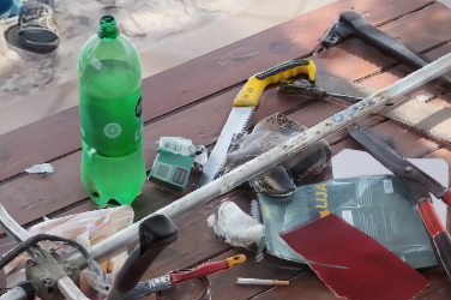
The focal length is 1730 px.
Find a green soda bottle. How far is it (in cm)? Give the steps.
Pixel: (113, 109)
Endpoints: (80, 120), (142, 118)
Size in the image = sqrt((142 - 80)^2 + (120 - 118)^2) = 62 px
Actual size: about 9.5 cm
Distance from the camera = focal length * actual size / size in the image = 1730 * 9.5 / 62 = 265.1 cm
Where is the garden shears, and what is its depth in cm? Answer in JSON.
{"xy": [409, 174], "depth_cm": 281.0}
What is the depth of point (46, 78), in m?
4.236
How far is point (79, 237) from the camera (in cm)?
249.5
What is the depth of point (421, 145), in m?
2.935
